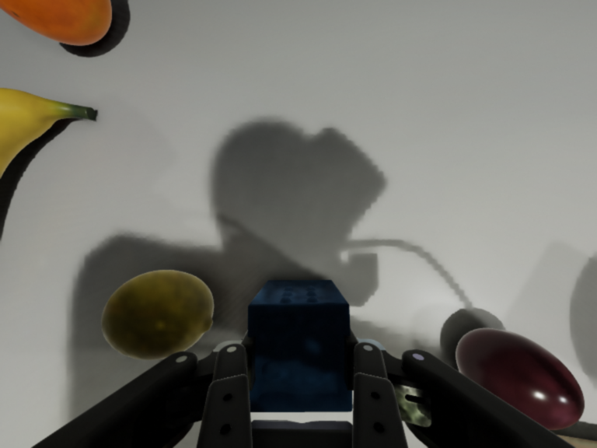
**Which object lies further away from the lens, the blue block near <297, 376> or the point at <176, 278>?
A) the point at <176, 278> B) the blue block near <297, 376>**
A)

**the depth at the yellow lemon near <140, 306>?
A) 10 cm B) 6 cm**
A)

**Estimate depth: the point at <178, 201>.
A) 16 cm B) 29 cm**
A)

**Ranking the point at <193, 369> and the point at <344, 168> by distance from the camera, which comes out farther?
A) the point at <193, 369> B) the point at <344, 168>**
B)

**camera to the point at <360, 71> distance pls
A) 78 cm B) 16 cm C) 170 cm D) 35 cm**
B)

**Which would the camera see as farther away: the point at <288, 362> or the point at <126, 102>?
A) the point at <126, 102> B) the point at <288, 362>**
A)

